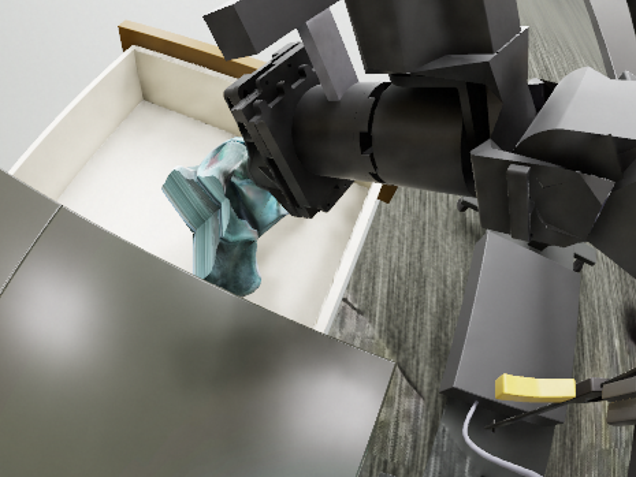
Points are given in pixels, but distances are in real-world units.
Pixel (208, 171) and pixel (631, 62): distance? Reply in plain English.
A string stretched from pixel (208, 171) to pixel (631, 62) would measure 65.3cm.

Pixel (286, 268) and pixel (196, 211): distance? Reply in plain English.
A string stretched from pixel (286, 268) to pixel (196, 211) would measure 16.7cm.

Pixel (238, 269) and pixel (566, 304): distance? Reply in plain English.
A string stretched from pixel (238, 269) to pixel (566, 304) would measure 107.1cm.

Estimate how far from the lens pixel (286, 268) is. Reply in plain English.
Pixel (286, 268) appears at a camera distance of 50.6cm.

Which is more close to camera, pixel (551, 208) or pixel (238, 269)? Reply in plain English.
Of pixel (238, 269) and pixel (551, 208), the one nearer the lens is pixel (551, 208).

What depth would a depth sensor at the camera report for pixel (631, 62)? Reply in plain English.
The estimated depth of pixel (631, 62) from the camera is 49.4cm.

